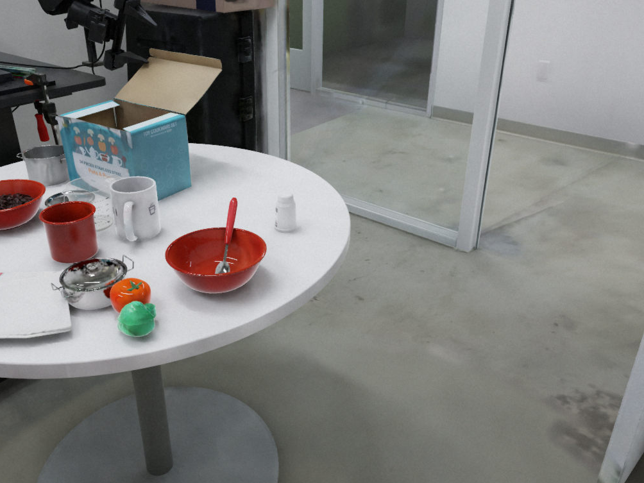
- Compare the depth of the small steel pot at (x=103, y=296) and the point at (x=276, y=434); which is closer to the camera?
- the small steel pot at (x=103, y=296)
- distance from camera to the teal box at (x=140, y=101)?
- roughly 1.3 m
- For the point at (x=237, y=408) and the red mug at (x=66, y=225), how much farther from the camera is the first?
- roughly 0.7 m
- How distant is the red mug at (x=66, y=225) from the point at (x=453, y=468)?
- roughly 1.1 m
- Depth reading at the point at (x=278, y=381)?
- roughly 1.8 m
- Tell me if the red bowl at (x=16, y=219) is farther away than the point at (x=112, y=479). (Y/N)
- N
